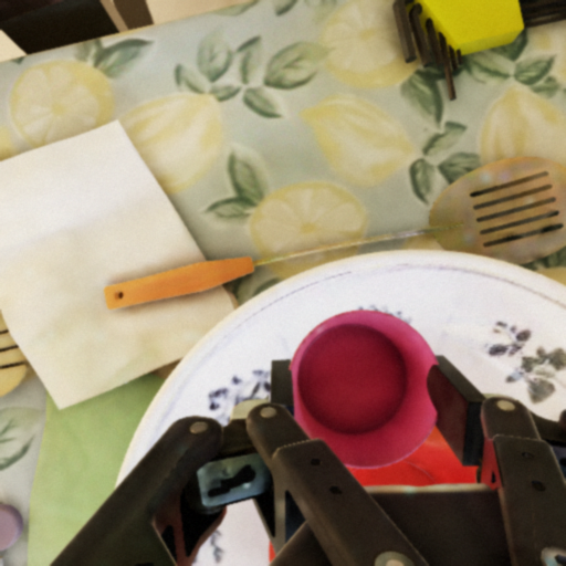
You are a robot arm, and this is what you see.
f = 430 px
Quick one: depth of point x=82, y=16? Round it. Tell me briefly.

About 0.38 meters.

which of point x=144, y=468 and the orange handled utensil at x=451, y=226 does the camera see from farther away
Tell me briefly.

The orange handled utensil at x=451, y=226 lies farther out.

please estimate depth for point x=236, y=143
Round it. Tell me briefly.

It's 0.31 meters away.

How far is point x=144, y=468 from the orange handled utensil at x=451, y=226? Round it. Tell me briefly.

Around 0.27 meters, point to point.

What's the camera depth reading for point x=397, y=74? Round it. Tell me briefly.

Roughly 0.32 meters.

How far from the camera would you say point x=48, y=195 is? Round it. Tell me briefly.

0.30 meters, roughly.

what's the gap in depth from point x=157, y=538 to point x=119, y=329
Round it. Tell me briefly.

I'd say 0.22 meters.

